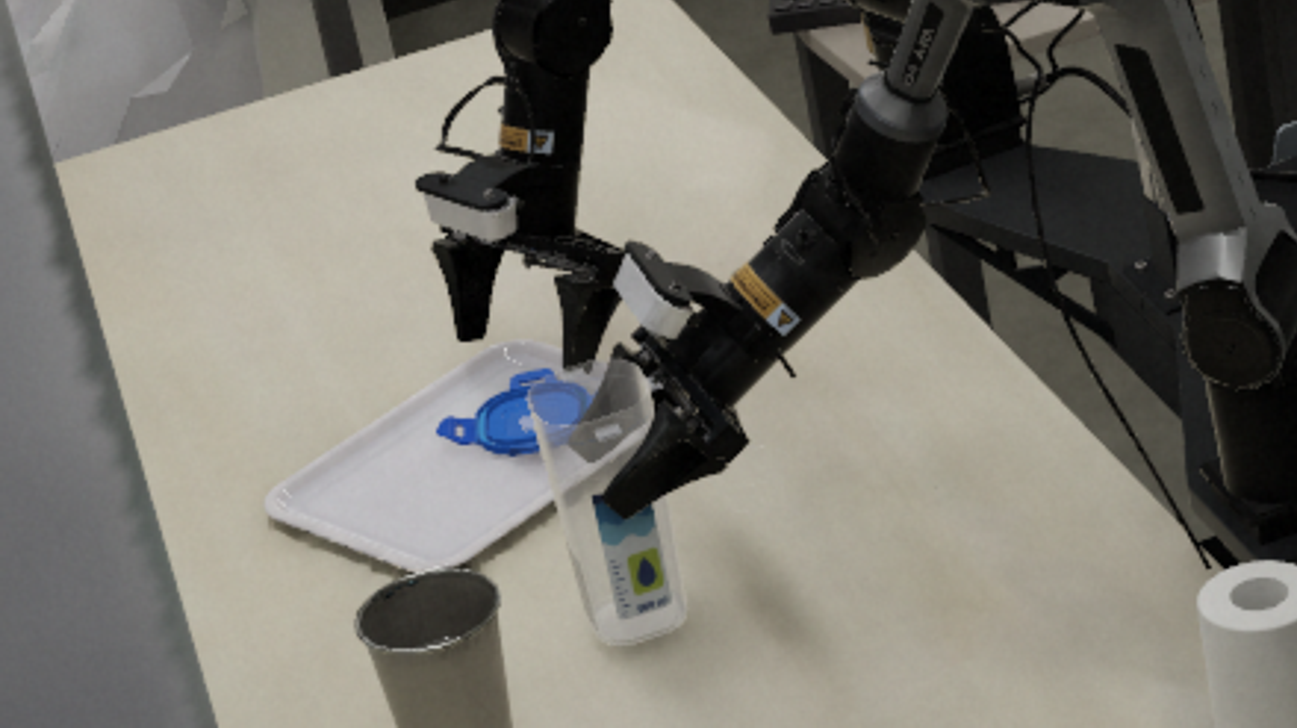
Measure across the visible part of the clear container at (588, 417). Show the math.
Real size ≈ 17.7 cm
Opposite edges: (577, 365), (669, 630)
Size in pixels = √((669 - 577)² + (630 - 365)²) = 281 px
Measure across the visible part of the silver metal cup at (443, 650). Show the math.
Real size ≈ 7.7 cm
Opposite edges: (371, 657), (501, 645)
Size in pixels = √((501 - 371)² + (657 - 645)²) = 131 px
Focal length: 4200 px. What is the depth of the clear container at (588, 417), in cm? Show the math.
Depth = focal length · real size / size in pixels = 4200 · 17.7 / 281 = 264.6 cm
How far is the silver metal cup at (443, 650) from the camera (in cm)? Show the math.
Depth = focal length · real size / size in pixels = 4200 · 7.7 / 131 = 246.9 cm
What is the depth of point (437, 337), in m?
3.064
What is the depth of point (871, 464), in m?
2.801
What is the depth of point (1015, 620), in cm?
260.6
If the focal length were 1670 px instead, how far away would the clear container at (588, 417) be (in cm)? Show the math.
Depth = focal length · real size / size in pixels = 1670 · 17.7 / 281 = 105.2 cm
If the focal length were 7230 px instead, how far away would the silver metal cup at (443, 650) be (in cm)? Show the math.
Depth = focal length · real size / size in pixels = 7230 · 7.7 / 131 = 425.0 cm
